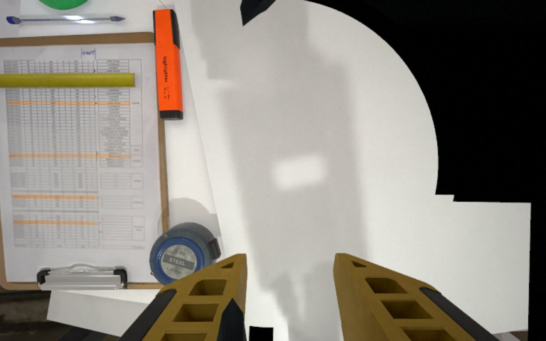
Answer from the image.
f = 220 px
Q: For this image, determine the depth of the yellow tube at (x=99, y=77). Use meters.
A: ~0.260 meters.
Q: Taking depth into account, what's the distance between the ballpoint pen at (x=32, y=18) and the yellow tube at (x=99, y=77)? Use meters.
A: ~0.106 meters.
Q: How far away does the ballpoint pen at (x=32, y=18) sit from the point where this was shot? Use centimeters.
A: ~26.0 centimeters.
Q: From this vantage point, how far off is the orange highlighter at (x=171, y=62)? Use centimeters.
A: ~24.9 centimeters.
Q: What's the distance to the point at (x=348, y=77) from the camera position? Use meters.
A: ~0.243 meters.
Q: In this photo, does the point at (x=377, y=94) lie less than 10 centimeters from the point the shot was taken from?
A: Nope.
